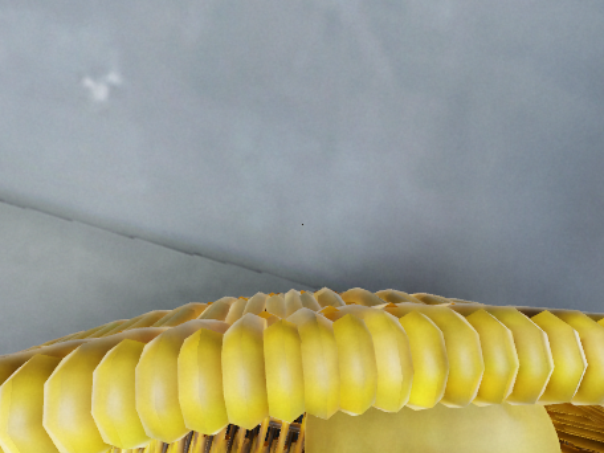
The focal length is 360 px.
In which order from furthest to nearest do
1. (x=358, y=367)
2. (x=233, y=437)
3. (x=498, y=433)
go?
(x=233, y=437) > (x=498, y=433) > (x=358, y=367)

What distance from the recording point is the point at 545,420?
0.052m

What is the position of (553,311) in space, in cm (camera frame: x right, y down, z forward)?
(2.1, 0.8, 2.6)

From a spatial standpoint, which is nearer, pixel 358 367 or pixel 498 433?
pixel 358 367

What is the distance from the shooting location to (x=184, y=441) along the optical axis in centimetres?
10.0

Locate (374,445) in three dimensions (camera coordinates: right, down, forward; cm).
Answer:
(1.4, 4.2, 6.1)

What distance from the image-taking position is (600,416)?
0.072 metres

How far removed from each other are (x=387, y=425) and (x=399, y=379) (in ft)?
0.160

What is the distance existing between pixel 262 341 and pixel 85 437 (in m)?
0.011

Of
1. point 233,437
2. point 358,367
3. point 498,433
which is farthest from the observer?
point 233,437

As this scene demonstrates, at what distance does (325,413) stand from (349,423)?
0.054 m

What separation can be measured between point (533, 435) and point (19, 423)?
2.50 inches

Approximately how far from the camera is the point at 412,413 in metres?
0.057

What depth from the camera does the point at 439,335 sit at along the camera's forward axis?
22 millimetres

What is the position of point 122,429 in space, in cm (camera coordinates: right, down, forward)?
(-1.0, 1.2, 2.2)

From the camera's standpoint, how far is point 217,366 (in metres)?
0.023

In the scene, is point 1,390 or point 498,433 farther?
point 498,433

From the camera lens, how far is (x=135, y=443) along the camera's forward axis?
0.023 meters

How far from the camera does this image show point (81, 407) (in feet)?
0.073

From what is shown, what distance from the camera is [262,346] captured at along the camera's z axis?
0.023m

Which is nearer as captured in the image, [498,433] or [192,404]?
[192,404]
